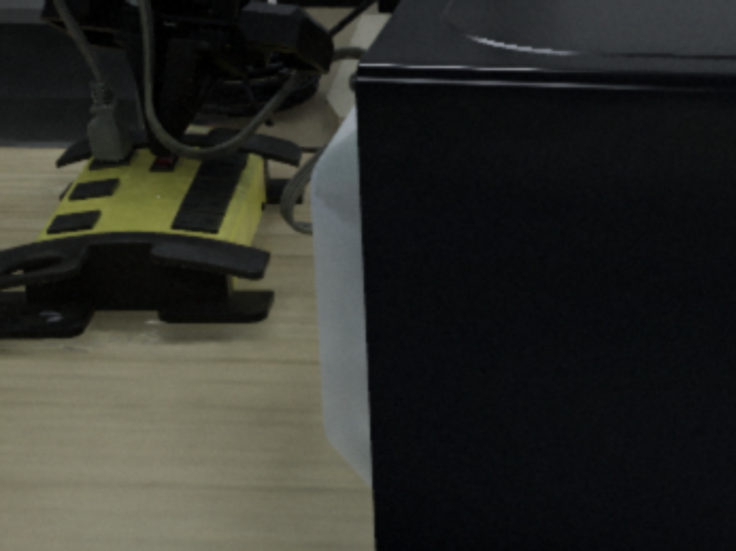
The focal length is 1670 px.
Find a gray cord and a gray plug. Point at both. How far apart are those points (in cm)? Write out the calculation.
Gray cord: pixel (149, 54), depth ≈ 104.7 cm
Gray plug: pixel (105, 141), depth ≈ 108.0 cm
Difference across the image ≈ 6.2 cm
Depth difference = 108.0 - 104.7 = 3.3 cm
Total distance = √(difference across the image² + depth difference²) = √(6.2² + 3.3²) = 7.0 cm
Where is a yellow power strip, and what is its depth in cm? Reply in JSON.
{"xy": [164, 230], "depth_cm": 98.2}
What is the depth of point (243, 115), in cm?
134.9
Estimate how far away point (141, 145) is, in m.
1.117
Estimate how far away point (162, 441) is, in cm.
83.7
